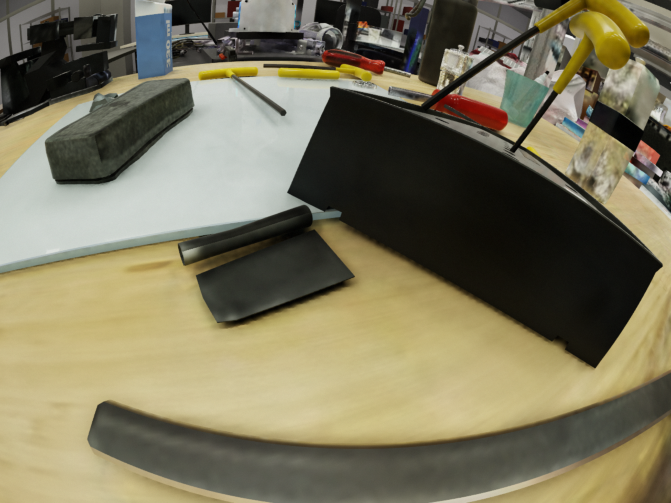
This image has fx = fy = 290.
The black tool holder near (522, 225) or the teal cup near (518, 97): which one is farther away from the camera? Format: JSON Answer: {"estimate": "teal cup"}
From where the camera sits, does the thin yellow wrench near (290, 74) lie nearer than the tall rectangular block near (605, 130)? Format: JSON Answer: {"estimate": false}
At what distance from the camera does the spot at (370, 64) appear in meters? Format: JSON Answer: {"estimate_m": 0.440}
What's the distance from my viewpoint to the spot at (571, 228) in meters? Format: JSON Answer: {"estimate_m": 0.070}
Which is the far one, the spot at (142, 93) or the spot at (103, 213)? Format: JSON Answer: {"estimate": "spot at (142, 93)"}
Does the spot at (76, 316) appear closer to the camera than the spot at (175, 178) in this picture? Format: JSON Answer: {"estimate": true}
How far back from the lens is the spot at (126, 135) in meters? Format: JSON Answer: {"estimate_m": 0.125}
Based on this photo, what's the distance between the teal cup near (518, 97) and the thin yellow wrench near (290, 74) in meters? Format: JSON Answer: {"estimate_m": 0.339}
